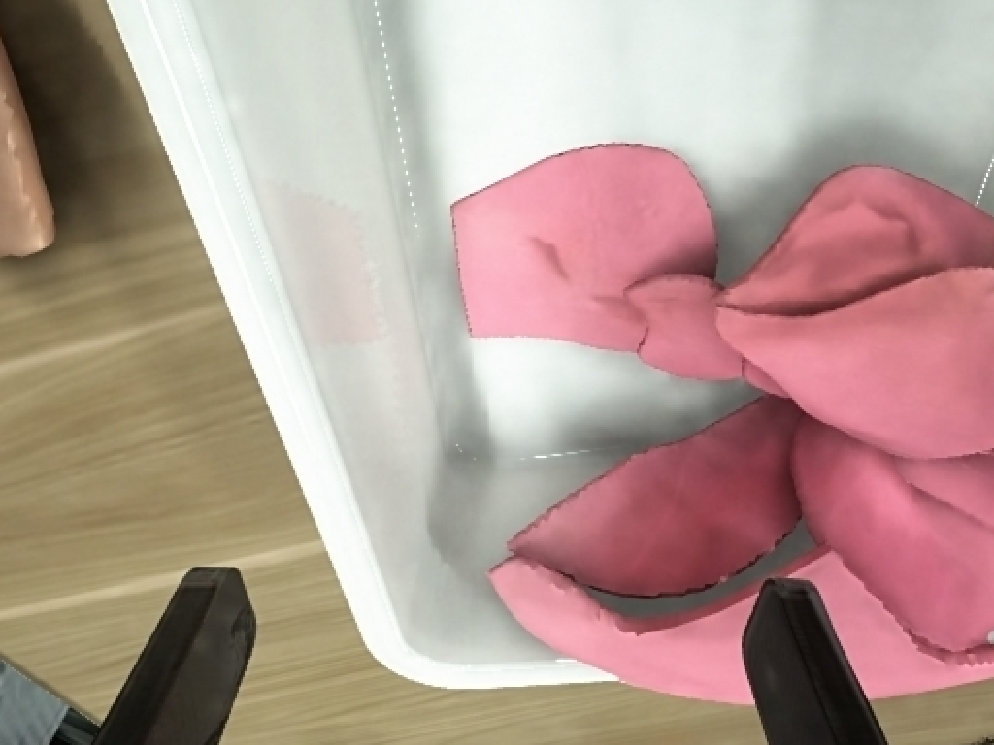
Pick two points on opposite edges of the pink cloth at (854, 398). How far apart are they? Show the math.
Physical size ≈ 18.0 cm
Opposite edges: (833, 172), (884, 698)
Size in pixels = √((884 - 833)² + (698 - 172)²) = 528 px
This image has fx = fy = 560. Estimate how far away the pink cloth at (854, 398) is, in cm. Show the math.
Depth = focal length · physical size / size in pixels = 560 · 18.0 / 528 = 19.1 cm
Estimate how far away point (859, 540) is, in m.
0.204
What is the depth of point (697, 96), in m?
0.194
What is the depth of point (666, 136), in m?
0.201
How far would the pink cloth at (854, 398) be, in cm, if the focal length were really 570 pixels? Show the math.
Depth = focal length · physical size / size in pixels = 570 · 18.0 / 528 = 19.4 cm
